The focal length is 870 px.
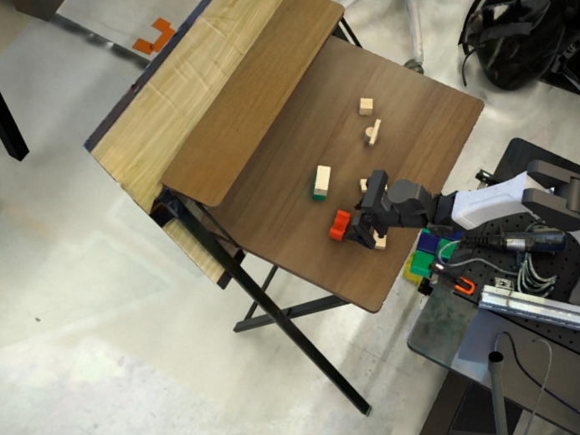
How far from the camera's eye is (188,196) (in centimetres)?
188.5

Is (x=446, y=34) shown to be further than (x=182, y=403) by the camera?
Yes

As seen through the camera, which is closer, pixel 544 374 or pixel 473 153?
pixel 544 374

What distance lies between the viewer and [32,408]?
2.504 m

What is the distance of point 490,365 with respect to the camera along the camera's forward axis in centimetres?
149.6

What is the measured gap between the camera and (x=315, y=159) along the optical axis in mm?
2080

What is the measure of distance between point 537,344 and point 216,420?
1.024 m

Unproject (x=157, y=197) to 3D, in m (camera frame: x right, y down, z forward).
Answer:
(-0.289, -0.045, 1.913)

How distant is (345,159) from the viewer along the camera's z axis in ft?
6.826

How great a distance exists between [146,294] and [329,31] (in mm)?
1040

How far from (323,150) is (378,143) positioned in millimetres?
135

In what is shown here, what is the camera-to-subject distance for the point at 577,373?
182.8 cm

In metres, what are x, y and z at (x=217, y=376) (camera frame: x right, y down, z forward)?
(-0.213, 0.463, 2.555)

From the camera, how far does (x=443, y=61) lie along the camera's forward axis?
10.110ft

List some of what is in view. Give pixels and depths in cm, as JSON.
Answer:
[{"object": "red arch block", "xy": [336, 232], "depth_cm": 196.3}]

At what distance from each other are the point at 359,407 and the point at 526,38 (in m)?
1.399

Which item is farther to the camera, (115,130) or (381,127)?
(381,127)

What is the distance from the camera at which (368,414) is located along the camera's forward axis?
2.510 meters
